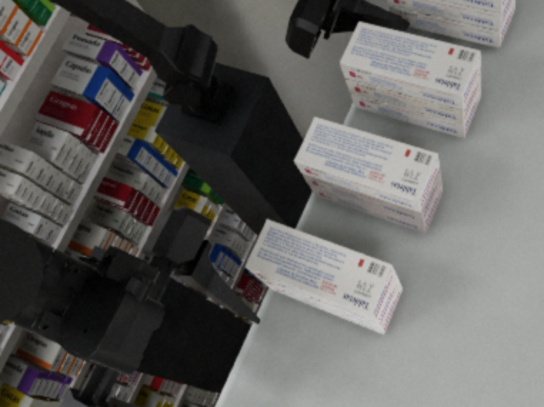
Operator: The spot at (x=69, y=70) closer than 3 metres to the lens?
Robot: yes
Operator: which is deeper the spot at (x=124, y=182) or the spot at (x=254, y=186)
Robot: the spot at (x=124, y=182)
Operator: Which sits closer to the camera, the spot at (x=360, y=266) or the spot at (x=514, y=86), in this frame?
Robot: The spot at (x=360, y=266), it seems.
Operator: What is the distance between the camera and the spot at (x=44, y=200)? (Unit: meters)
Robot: Maybe 1.395 metres.
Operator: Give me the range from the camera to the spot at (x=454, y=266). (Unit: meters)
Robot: 0.563 metres or so.
